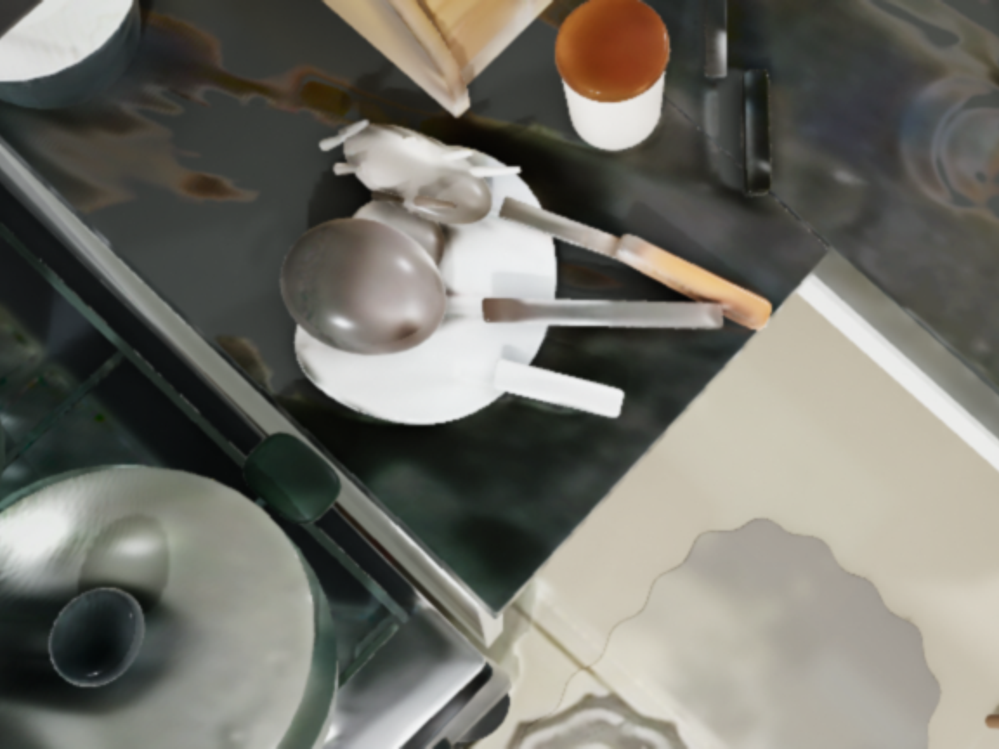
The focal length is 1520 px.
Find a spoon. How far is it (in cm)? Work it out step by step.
Position in the image: (465, 196)
Opposite edges: (321, 142), (492, 199)
Size in pixels = √((492 - 321)² + (199 - 142)²) = 180 px
True size ≈ 11.1 cm
Depth = focal length × true size / size in pixels = 1520 × 11.1 / 180 = 93.7 cm
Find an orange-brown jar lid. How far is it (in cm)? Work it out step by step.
Position in the image: (609, 47)
Opposite edges: (555, 51), (669, 51)
Size in pixels = 669 - 555 = 114 px
True size ≈ 6.9 cm
Depth = focal length × true size / size in pixels = 1520 × 6.9 / 114 = 92.0 cm
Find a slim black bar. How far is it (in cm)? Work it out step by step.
Position in the image: (758, 78)
Opposite edges: (753, 69), (757, 195)
Size in pixels = √((757 - 753)² + (195 - 69)²) = 126 px
True size ≈ 8.7 cm
Depth = focal length × true size / size in pixels = 1520 × 8.7 / 126 = 105.0 cm
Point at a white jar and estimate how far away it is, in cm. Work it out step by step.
Position in the image: (640, 117)
Opposite edges: (570, 116), (660, 110)
Size in pixels = √((660 - 570)² + (116 - 110)²) = 90 px
True size ≈ 5.8 cm
Depth = focal length × true size / size in pixels = 1520 × 5.8 / 90 = 98.0 cm
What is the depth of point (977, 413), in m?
1.065
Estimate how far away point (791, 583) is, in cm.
184.5
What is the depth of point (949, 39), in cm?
104.9
